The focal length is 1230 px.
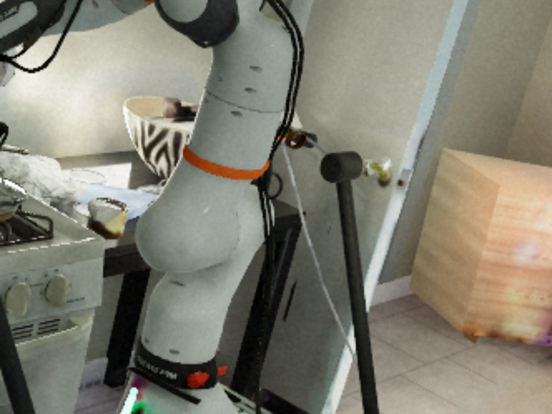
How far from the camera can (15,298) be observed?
202.1 cm

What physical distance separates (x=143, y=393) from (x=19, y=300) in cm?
36.8

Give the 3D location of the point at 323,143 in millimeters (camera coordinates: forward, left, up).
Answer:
(3469, -129, 174)

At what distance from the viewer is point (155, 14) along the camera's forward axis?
3.224 metres

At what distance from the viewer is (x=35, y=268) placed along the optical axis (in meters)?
2.057

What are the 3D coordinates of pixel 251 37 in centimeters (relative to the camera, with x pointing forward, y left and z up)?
(161.5, 3.2, 21.9)

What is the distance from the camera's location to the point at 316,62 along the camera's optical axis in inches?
140.50

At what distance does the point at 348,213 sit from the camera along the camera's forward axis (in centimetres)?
200.9

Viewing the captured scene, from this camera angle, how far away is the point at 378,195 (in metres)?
3.157

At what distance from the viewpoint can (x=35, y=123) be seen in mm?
3032

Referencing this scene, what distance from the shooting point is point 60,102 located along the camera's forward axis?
3072 millimetres

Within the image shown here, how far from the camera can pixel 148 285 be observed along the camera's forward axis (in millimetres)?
3645

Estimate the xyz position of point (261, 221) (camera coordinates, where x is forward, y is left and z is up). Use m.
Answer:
(1.766, 0.020, -0.021)
